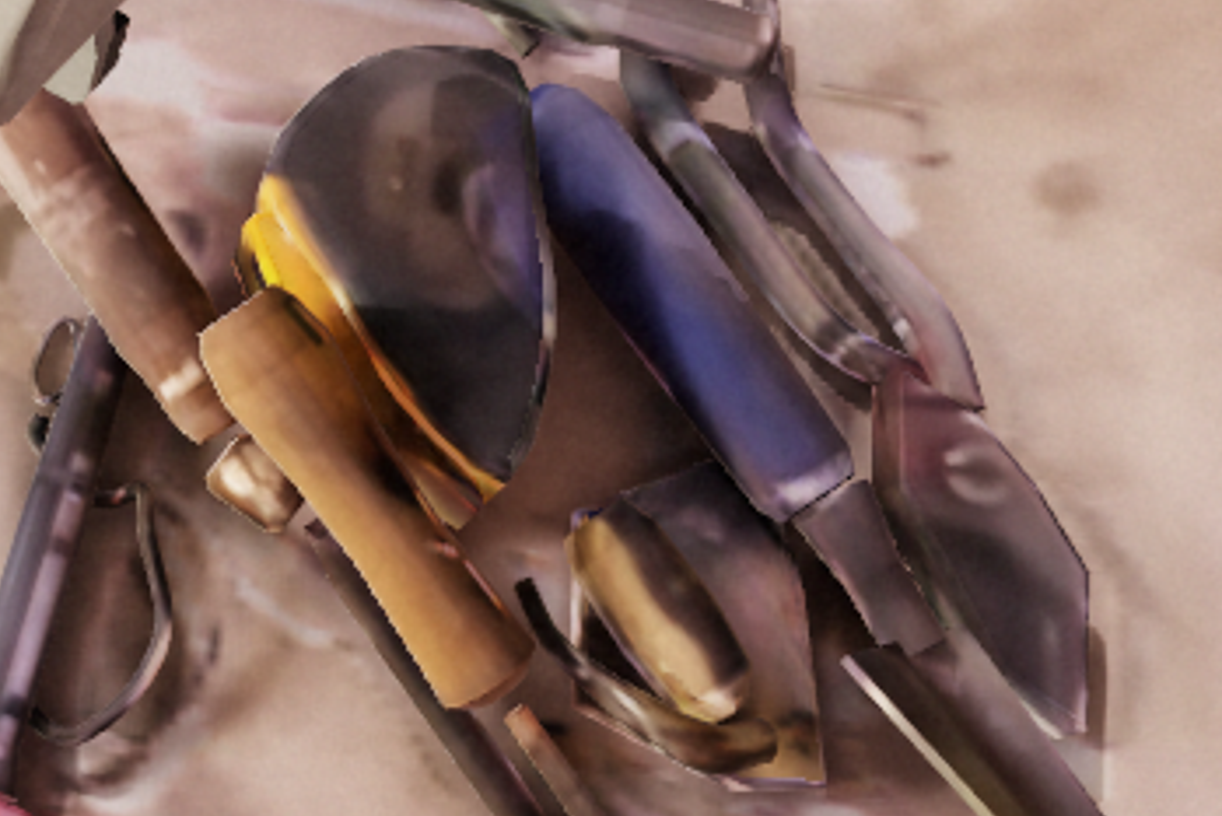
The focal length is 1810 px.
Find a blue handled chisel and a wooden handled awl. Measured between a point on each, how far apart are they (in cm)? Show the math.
Blue handled chisel: at (653, 306), depth ≈ 50.4 cm
Wooden handled awl: at (257, 365), depth ≈ 44.4 cm
Gap across the image ≈ 10.8 cm
Depth gap = 50.4 - 44.4 = 6.0 cm
Total distance = √(gap across the image² + depth gap²) = √(10.8² + 6.0²) = 12.4 cm
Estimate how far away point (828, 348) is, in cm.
53.6
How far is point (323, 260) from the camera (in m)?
0.478
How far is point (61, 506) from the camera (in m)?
0.470
